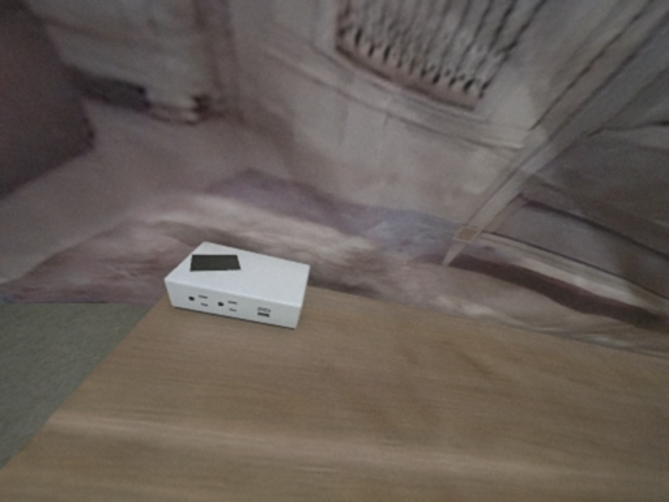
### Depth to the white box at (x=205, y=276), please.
209 mm.

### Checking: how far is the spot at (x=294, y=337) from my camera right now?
232 mm.

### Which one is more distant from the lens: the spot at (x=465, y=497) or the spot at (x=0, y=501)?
The spot at (x=465, y=497).

